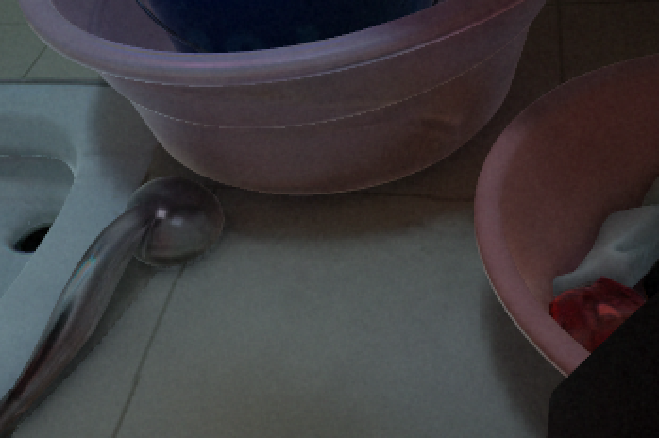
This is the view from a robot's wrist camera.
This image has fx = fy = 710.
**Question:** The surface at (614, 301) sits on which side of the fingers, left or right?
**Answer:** right

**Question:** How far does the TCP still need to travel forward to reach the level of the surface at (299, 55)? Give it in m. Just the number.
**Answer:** 0.384

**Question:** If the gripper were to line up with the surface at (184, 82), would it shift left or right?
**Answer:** left

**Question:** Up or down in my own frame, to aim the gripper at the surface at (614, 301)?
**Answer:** down

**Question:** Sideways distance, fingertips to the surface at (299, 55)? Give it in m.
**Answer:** right 0.033

